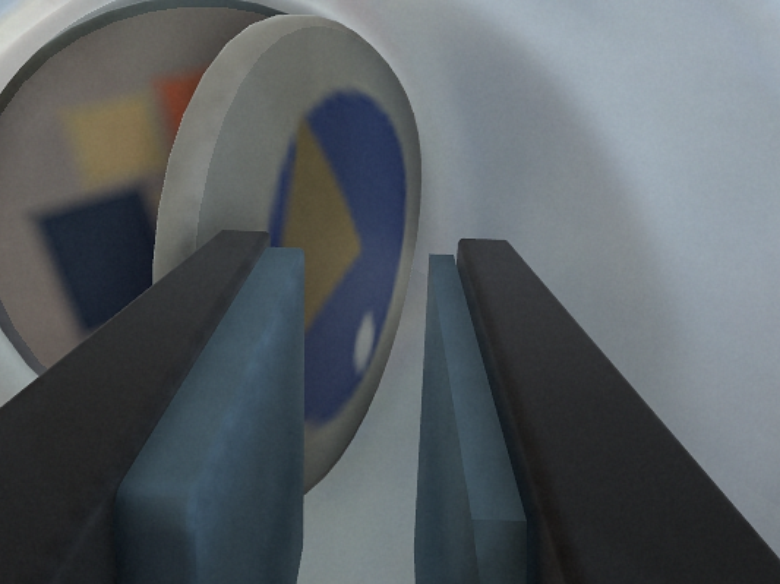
the spot at pixel (180, 188) side relative to gripper (left/right) = left
the spot at pixel (283, 240) lateral offset from jaws (cm; positive means right) = -1.0
sideways move to the spot at pixel (675, 224) (cm; use signs: + is right) = +3.0
